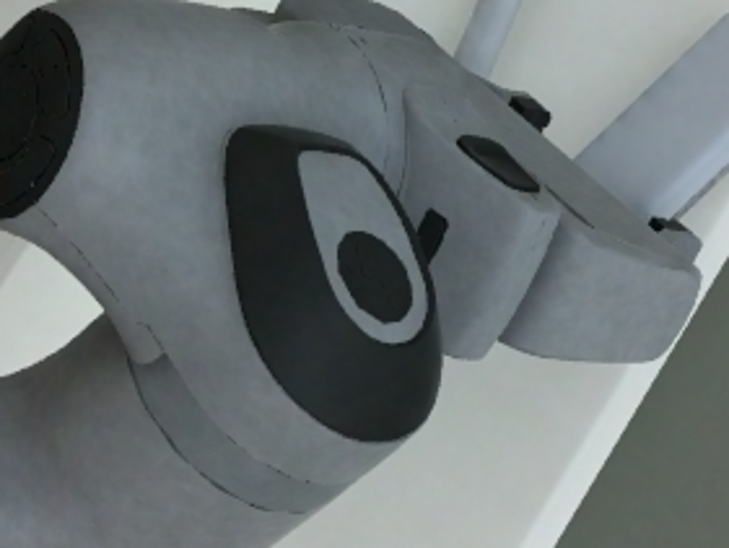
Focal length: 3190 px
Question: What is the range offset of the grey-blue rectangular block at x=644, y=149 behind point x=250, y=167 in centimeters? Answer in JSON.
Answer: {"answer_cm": 22.3}

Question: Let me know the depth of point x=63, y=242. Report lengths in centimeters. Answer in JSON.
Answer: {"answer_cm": 100.8}

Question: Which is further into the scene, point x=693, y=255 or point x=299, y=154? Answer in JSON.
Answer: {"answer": "point x=693, y=255"}

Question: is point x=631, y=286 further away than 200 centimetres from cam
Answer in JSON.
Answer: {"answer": false}

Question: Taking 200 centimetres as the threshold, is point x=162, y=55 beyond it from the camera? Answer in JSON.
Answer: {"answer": false}

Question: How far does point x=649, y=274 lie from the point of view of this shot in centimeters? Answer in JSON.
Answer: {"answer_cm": 110.5}

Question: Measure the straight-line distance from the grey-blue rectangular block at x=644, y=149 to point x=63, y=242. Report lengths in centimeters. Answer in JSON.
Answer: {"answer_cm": 30.5}

